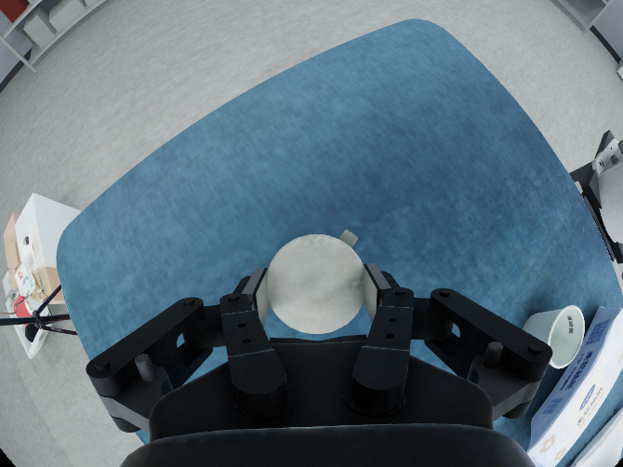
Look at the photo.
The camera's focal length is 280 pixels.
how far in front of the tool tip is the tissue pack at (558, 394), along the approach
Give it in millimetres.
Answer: 19 millimetres
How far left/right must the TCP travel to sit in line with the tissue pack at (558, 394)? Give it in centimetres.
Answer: right: 31.6 centimetres
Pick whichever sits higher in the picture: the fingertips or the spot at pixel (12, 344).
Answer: the fingertips
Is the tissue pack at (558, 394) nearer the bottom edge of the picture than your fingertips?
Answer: yes
